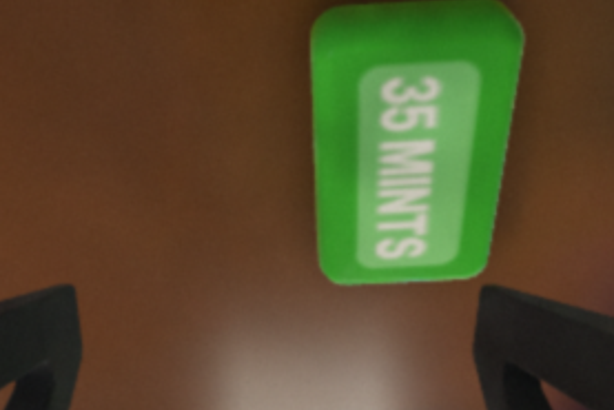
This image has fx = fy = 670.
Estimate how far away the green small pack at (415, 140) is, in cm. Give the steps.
Actual span ≈ 4.8 cm
Edges: (314, 144), (507, 137)
Apparent span = √((507 − 314)² + (144 − 137)²) = 193 px
Depth = focal length × actual span / apparent span = 670 × 4.8 / 193 = 16.7 cm
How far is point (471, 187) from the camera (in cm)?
17.3
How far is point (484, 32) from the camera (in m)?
0.149
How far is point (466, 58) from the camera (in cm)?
15.2
